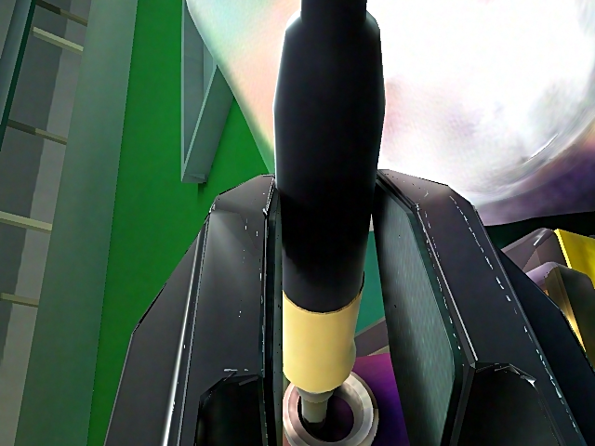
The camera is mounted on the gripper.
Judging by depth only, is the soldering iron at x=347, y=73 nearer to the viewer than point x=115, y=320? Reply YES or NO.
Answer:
YES
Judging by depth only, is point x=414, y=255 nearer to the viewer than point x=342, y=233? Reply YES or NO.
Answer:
YES
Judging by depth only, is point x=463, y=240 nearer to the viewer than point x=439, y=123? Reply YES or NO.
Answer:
YES
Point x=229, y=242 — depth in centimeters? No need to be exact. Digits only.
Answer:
7
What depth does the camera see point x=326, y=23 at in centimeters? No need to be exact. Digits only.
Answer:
7
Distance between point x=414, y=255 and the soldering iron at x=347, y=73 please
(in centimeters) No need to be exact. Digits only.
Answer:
2
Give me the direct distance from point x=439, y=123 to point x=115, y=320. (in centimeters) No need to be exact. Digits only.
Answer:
72
